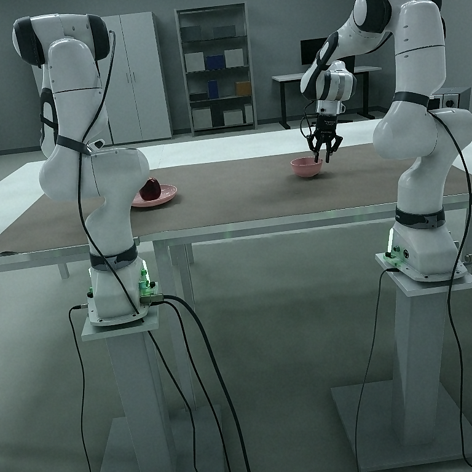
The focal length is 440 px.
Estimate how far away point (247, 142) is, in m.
2.387
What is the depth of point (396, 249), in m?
1.188
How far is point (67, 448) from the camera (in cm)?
155.9
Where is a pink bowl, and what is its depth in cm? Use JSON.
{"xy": [305, 166], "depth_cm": 162.6}
